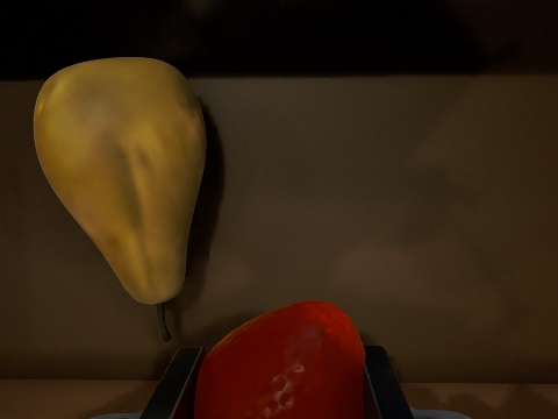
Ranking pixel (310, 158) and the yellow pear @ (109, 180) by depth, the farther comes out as pixel (310, 158).
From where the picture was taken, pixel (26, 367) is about 25 cm away.
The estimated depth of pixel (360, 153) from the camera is 23 cm.
